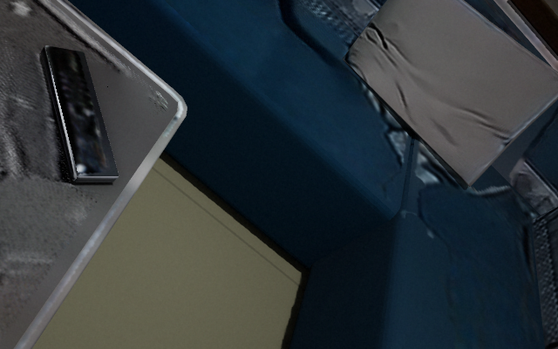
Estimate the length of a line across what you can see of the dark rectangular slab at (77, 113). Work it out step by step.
Actual size ≈ 4.7 cm
Edge pixels: (57, 119), (100, 108)
Size in pixels = √((100 - 57)² + (119 - 108)²) = 44 px
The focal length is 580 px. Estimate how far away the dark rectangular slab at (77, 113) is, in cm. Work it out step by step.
Distance = focal length · actual size / size in pixels = 580 · 4.7 / 44 = 62.0 cm
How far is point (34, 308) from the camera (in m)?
0.481
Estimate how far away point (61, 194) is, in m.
0.550
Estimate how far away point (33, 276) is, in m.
0.494
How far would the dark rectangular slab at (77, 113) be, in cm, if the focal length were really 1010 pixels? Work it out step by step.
Distance = focal length · actual size / size in pixels = 1010 · 4.7 / 44 = 107.9 cm
